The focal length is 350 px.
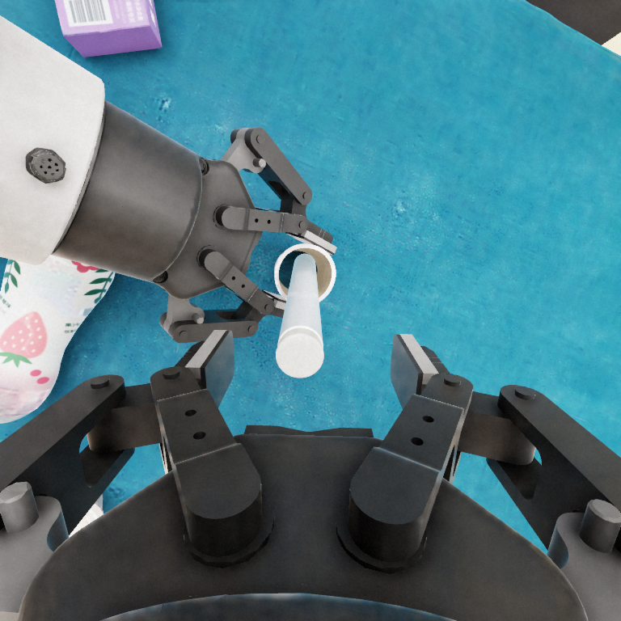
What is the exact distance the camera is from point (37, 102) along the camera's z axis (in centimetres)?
11.9

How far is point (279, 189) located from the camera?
244mm

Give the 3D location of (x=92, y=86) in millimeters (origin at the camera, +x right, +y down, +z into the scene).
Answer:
(-84, -87, 136)

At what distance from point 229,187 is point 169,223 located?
53 mm

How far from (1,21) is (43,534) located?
16.1cm

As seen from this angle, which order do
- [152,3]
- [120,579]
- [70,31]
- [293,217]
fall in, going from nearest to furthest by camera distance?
[120,579] < [293,217] < [70,31] < [152,3]

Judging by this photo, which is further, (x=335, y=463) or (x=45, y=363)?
(x=45, y=363)

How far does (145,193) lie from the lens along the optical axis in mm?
151

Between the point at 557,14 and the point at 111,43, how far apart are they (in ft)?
1.575

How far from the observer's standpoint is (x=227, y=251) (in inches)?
8.44

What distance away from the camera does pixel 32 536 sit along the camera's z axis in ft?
0.211

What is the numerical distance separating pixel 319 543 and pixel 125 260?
152 millimetres

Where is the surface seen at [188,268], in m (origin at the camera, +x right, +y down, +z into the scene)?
(-0.070, -0.024, 0.202)

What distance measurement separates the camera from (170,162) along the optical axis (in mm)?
160

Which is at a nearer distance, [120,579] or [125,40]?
[120,579]

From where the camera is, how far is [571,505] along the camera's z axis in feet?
0.243

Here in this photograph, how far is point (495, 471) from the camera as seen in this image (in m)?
0.103
